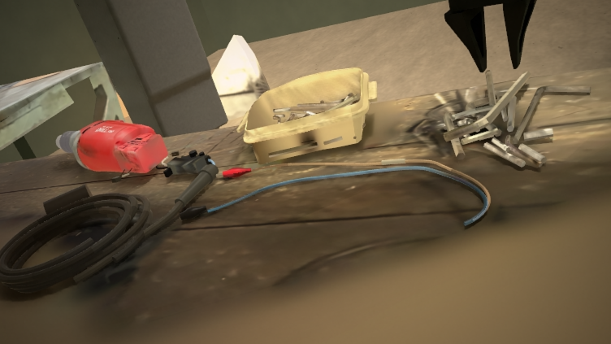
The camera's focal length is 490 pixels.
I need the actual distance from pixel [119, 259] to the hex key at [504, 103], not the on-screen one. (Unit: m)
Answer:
0.436 m
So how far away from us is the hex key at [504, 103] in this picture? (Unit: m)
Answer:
0.527 m
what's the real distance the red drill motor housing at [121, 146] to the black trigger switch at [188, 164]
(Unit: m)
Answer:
0.116 m
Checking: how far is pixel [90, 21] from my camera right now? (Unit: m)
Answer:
1.013 m
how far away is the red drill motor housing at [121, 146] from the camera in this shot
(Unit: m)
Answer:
0.688 m
